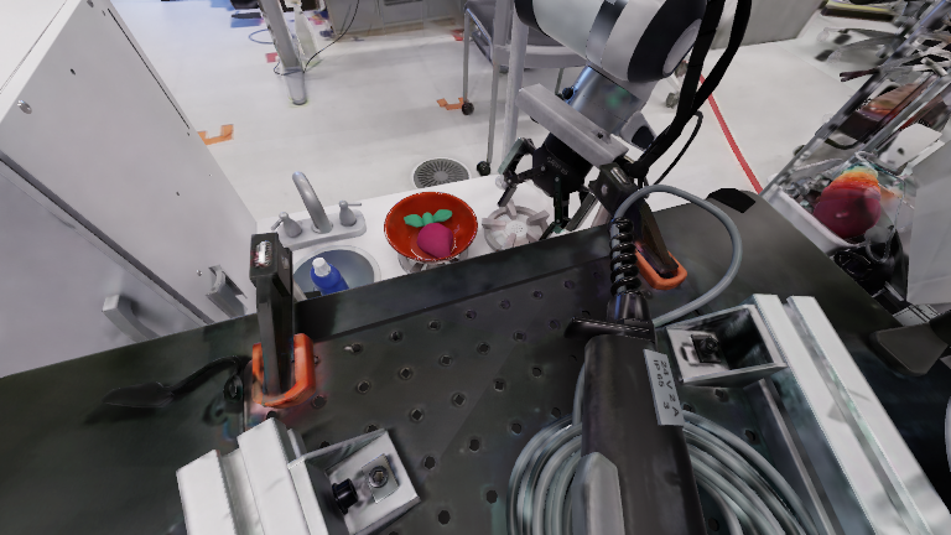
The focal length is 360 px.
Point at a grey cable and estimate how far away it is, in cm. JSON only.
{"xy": [633, 198], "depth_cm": 25.3}
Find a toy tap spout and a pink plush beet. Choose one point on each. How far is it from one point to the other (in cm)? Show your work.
Toy tap spout: at (315, 208), depth ≈ 53.3 cm
Pink plush beet: at (441, 235), depth ≈ 60.0 cm
Gap across the image ≈ 18.5 cm
Depth gap = 60.0 - 53.3 = 6.7 cm
Total distance = √(gap across the image² + depth gap²) = √(18.5² + 6.7²) = 19.7 cm
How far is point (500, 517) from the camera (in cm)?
17.7
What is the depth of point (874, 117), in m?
1.498
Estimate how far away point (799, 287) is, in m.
0.278
